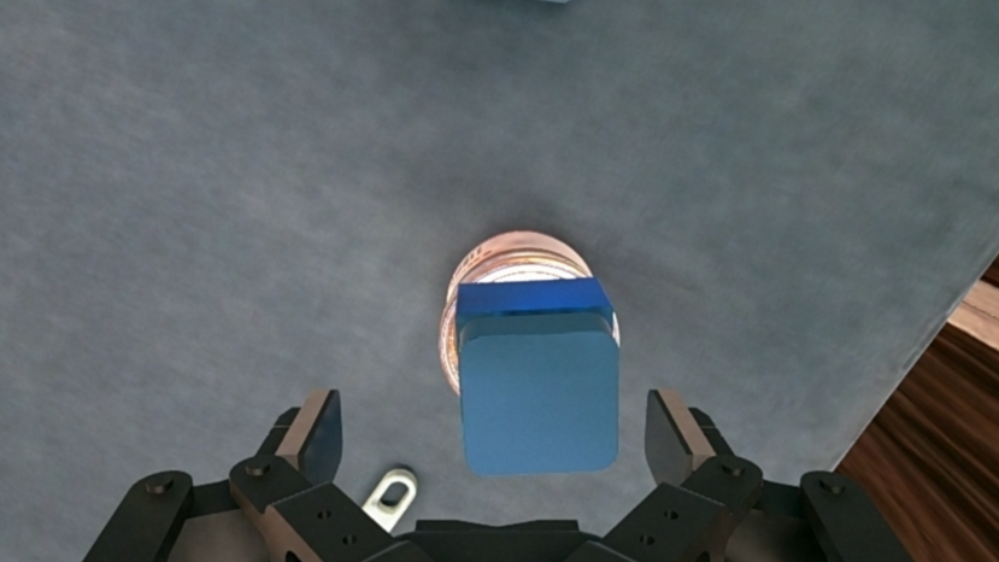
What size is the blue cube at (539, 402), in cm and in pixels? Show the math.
Actual size ≈ 8.0 cm
Edges: (534, 279), (543, 473)
Apparent size = √((543 − 534)² + (473 − 279)²) = 194 px
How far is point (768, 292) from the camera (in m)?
0.375
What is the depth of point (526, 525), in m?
0.129
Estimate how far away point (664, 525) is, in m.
0.118
